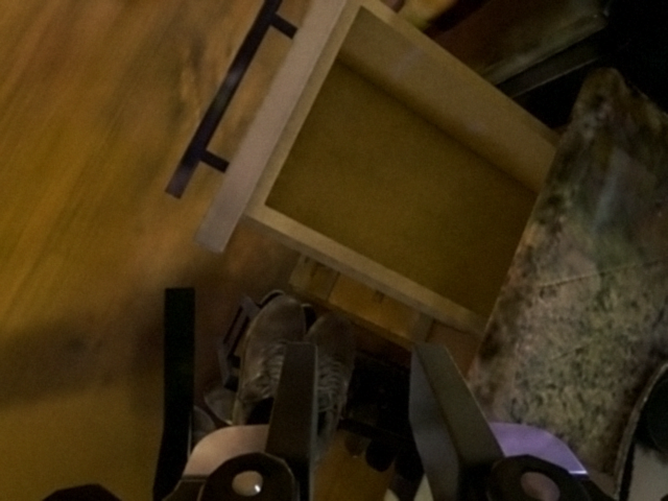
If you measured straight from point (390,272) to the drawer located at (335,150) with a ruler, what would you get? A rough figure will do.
13 cm
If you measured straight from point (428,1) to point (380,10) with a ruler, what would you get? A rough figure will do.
16 cm
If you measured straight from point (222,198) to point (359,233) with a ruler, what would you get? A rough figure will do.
16 cm
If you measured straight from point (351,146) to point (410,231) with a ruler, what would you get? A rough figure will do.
10 cm
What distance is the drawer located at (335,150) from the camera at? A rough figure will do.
36 cm
